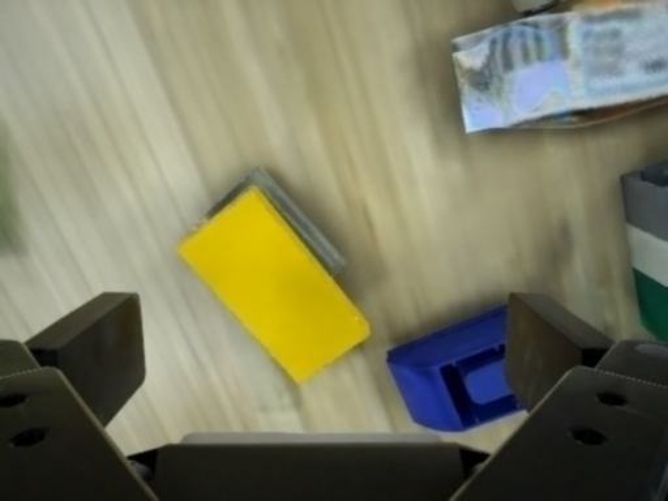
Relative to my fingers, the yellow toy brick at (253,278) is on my left.
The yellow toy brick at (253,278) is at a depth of seventeen centimetres.
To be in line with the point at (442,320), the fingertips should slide five centimetres to the right.
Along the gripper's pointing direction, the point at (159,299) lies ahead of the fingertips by seven centimetres.
